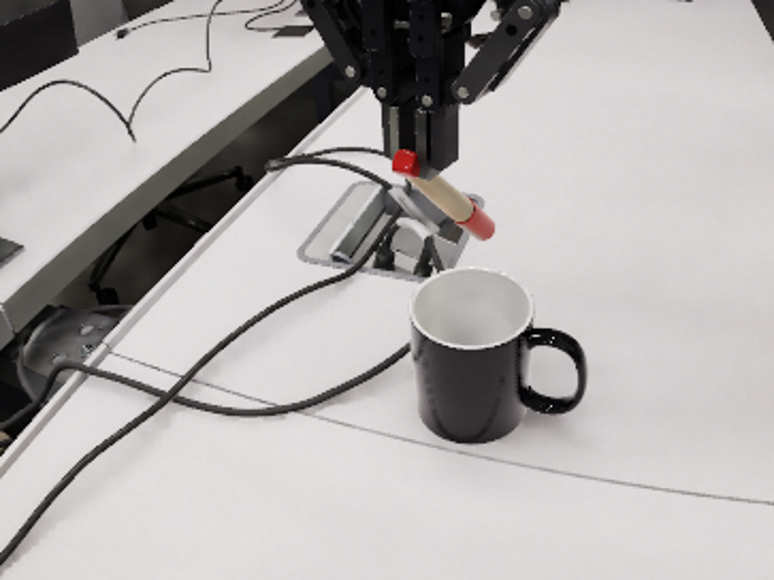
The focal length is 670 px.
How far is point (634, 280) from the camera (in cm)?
59.5
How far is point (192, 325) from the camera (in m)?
0.562
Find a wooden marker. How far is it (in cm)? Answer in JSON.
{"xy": [438, 195], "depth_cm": 34.2}
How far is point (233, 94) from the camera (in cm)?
102.2
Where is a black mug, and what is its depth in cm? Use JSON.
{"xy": [468, 387], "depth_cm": 41.2}
